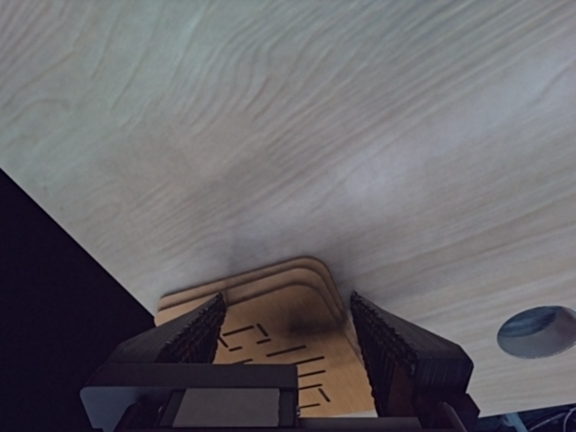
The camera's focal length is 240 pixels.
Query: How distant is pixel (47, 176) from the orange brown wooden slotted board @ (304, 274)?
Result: 17.7 cm.
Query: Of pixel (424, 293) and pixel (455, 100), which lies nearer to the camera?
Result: Pixel (455, 100).
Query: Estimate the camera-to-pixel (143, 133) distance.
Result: 13.6 cm.
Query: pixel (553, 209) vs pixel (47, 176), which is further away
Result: Pixel (47, 176).
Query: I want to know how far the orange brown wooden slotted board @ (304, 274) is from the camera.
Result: 15.3 cm.
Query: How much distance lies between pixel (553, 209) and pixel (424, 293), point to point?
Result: 8.0 cm.
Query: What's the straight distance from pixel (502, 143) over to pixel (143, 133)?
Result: 18.5 cm.
